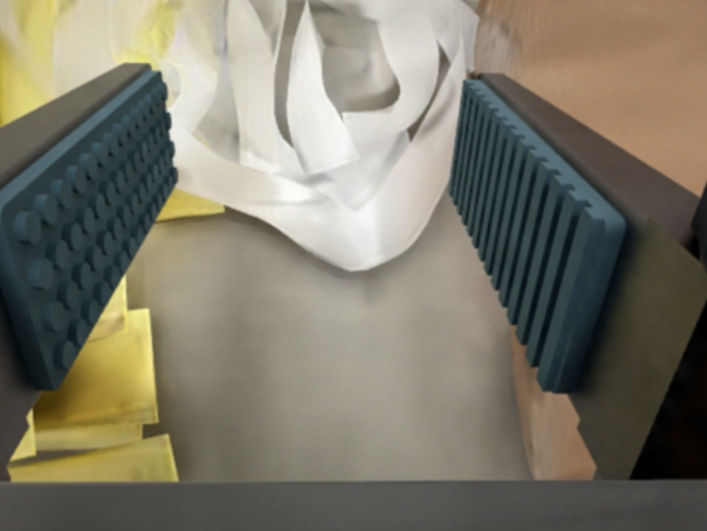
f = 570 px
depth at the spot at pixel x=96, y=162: 7.0 centimeters
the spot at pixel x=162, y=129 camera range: 9.9 centimeters
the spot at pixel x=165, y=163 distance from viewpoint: 10.2 centimeters
